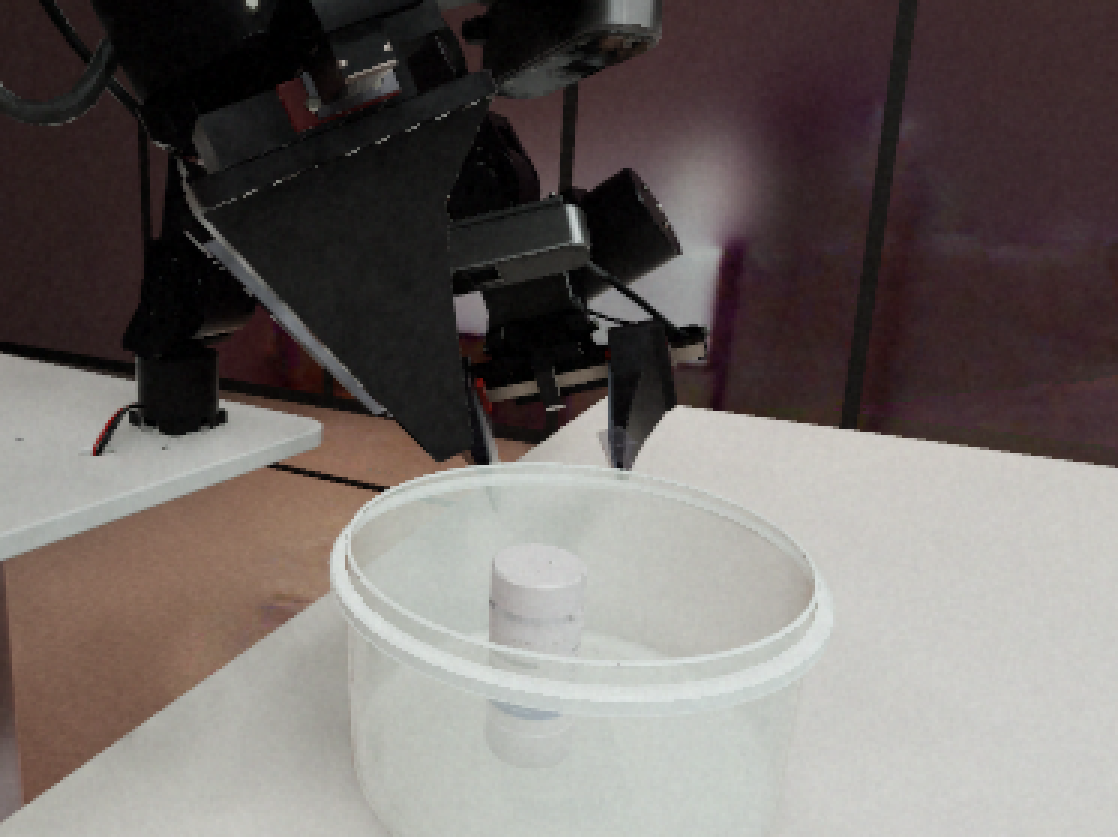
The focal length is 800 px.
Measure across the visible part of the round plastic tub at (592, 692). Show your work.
True span ≈ 12.6 cm
Edge pixels: (348, 631), (793, 743)
Span in pixels = sqrt((793 - 348)^2 + (743 - 631)^2) = 459 px
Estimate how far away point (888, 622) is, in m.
0.373
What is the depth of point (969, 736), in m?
0.293
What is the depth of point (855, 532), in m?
0.479
